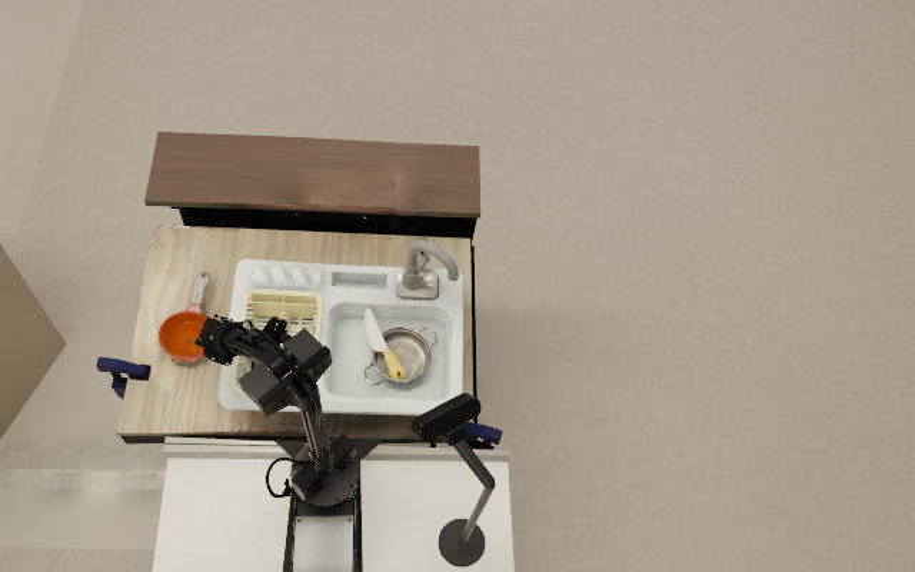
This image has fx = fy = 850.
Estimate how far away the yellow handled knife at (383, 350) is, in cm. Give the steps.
Actual size ≈ 12.1 cm
Endpoints: (364, 316), (399, 378)
Apparent size = sqrt((399 - 364)^2 + (378 - 316)^2) = 71 px
Depth = focal length * actual size / apparent size = 850 * 12.1 / 71 = 144.9 cm
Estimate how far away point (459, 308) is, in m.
1.466
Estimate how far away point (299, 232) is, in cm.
160.2
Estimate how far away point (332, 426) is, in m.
1.432
